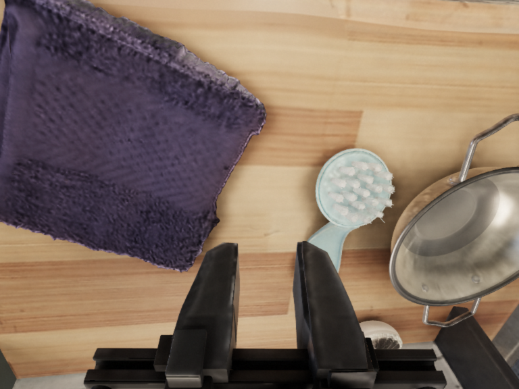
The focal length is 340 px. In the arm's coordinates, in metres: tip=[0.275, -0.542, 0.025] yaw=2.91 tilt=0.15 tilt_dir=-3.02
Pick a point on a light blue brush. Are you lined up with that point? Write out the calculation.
Light blue brush: at (366, 179)
Spot straight below the gripper: (248, 189)
Offset right in the image ≈ 0.054 m
Offset up in the image ≈ 0.014 m
Image right, in the arm's axes = (cos(yaw), sin(yaw)) = (cos(2.91), sin(2.91)) = (-0.973, 0.230)
Image up, in the arm's axes = (-sin(yaw), cos(yaw)) = (-0.230, -0.973)
Move = offset right * image right + offset up * image up = 0.054 * (-0.973, 0.230) + 0.014 * (-0.230, -0.973) = (-0.056, -0.001) m
Target = tip + move = (0.275, -0.542) + (-0.056, -0.001) = (0.219, -0.543) m
Distance to move = sqrt((-0.056)^2 + (-0.001)^2) = 0.056 m
Lined up (within 0.02 m)? 0.056 >= 0.02, so no
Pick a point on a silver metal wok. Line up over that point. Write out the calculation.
Silver metal wok: at (454, 267)
Spot straight below the gripper: (248, 189)
Offset right in the image ≈ 0.132 m
Offset up in the image ≈ -0.064 m
Image right, in the arm's axes = (cos(yaw), sin(yaw)) = (cos(2.91), sin(2.91)) = (-0.973, 0.230)
Image up, in the arm's axes = (-sin(yaw), cos(yaw)) = (-0.230, -0.973)
Move = offset right * image right + offset up * image up = 0.132 * (-0.973, 0.230) + (-0.064) * (-0.230, -0.973) = (-0.114, 0.093) m
Target = tip + move = (0.275, -0.542) + (-0.114, 0.093) = (0.161, -0.449) m
Distance to move = sqrt((-0.114)^2 + 0.093^2) = 0.147 m
Lined up before the move (within 0.02 m)? 0.147 >= 0.02, so no
